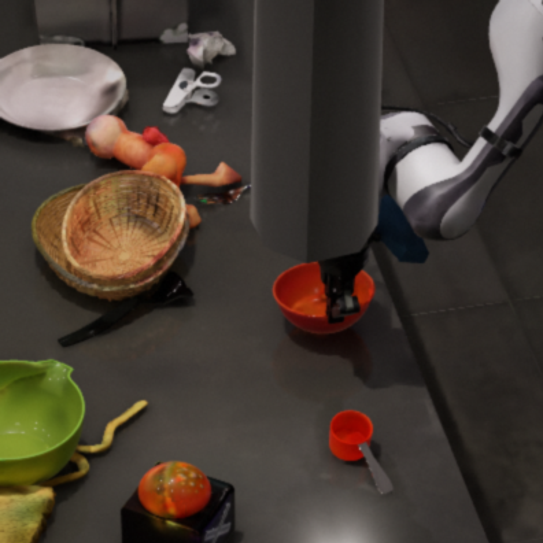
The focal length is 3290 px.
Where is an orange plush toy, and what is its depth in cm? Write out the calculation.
Pixel: (111, 135)
Opposite edges: (87, 125), (232, 183)
Size in pixels = √((232 − 87)² + (183 − 125)²) = 156 px
True size ≈ 22.3 cm
Depth = focal length × true size ÷ size in pixels = 3290 × 22.3 ÷ 156 = 470.3 cm
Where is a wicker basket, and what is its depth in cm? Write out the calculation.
Pixel: (92, 254)
Opposite edges: (62, 228), (182, 228)
Size in pixels = 182 − 62 = 120 px
True size ≈ 16.6 cm
Depth = focal length × true size ÷ size in pixels = 3290 × 16.6 ÷ 120 = 455.1 cm
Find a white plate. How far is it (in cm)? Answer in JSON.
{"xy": [59, 96], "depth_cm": 484.2}
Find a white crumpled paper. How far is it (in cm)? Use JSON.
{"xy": [215, 41], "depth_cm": 490.5}
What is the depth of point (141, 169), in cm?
461.4
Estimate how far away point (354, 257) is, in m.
4.24
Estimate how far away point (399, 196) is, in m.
4.15
